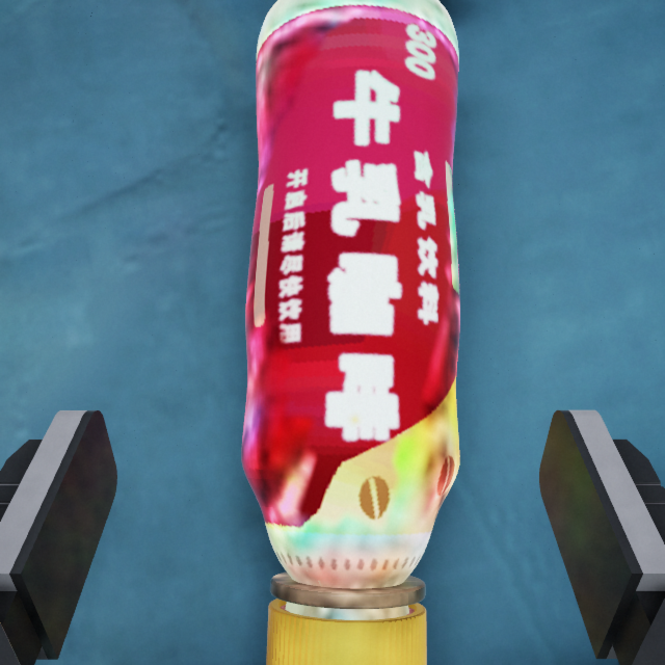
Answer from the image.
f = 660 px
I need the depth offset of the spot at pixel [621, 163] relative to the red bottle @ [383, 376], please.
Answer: 7 cm
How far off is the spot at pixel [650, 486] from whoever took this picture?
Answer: 11 cm
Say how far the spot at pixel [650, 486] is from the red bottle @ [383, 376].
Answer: 5 cm
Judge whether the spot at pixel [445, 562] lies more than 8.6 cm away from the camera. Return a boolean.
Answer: True
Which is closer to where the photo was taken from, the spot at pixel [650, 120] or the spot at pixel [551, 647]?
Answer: The spot at pixel [551, 647]
